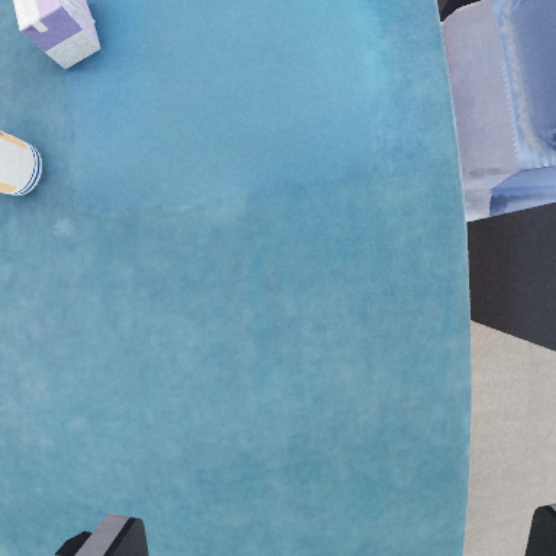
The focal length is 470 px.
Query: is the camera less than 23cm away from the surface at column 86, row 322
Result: Nope.
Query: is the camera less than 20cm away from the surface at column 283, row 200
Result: Nope.
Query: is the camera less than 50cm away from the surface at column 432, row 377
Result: Yep.
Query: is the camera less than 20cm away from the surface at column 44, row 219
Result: Nope.
